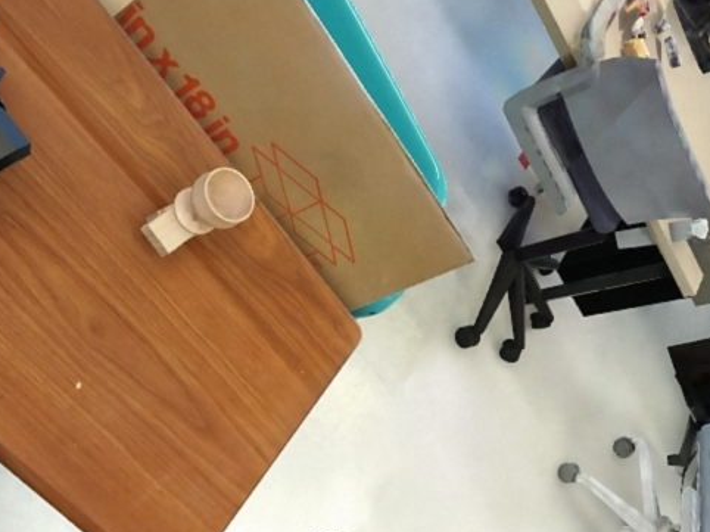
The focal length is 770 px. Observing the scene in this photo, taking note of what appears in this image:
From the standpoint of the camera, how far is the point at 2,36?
69.1 cm

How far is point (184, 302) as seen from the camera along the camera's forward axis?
74.5 centimetres

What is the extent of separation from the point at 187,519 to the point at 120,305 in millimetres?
199

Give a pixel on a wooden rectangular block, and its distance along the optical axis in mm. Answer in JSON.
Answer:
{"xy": [167, 240], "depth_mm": 678}

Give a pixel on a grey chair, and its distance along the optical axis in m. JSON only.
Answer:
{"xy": [644, 159], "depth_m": 1.591}

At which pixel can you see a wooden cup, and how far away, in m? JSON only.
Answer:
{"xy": [218, 198], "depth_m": 0.685}

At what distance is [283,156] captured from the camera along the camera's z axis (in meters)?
0.80

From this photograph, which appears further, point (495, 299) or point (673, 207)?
point (495, 299)

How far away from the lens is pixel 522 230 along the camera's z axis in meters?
2.20

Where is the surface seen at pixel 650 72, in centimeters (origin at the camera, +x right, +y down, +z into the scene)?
(56.4, -36.9, 146.0)

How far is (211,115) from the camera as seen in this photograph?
807 millimetres

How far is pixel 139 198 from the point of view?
0.74 meters

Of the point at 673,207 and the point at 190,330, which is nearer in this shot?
the point at 190,330

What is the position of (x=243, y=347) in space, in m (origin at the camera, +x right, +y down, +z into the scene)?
(-0.108, 0.080, 0.775)

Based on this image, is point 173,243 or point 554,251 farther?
point 554,251

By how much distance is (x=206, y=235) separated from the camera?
77.6 centimetres

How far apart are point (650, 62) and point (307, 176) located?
3.096 feet

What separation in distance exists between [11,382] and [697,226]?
1573 millimetres

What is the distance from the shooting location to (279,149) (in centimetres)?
80.1

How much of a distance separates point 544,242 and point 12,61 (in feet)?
5.21
